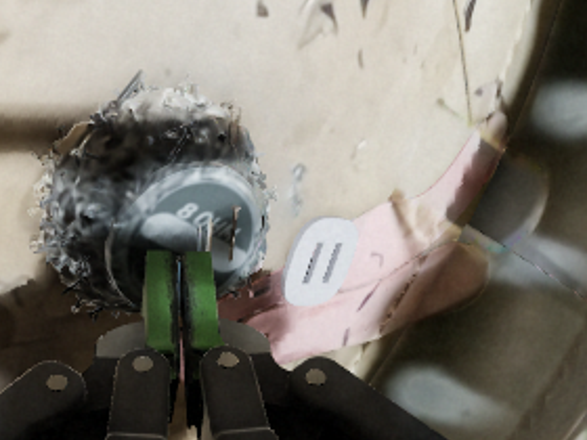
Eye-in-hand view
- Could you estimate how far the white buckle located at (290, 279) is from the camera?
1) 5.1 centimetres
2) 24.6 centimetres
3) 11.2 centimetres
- 2) 24.6 centimetres
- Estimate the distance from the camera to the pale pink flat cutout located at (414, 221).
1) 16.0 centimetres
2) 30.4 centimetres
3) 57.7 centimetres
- 2) 30.4 centimetres
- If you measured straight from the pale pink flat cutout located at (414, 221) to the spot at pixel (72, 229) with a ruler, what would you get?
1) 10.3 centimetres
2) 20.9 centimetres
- 2) 20.9 centimetres
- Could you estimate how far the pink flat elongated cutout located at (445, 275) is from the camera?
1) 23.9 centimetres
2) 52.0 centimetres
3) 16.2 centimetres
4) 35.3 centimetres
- 4) 35.3 centimetres
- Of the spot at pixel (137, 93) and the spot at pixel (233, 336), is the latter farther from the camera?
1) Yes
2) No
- 2) No
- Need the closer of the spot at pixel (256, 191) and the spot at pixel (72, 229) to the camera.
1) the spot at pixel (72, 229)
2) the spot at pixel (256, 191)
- 1) the spot at pixel (72, 229)
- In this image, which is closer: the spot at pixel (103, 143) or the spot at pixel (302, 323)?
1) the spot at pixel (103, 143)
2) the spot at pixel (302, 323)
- 1) the spot at pixel (103, 143)
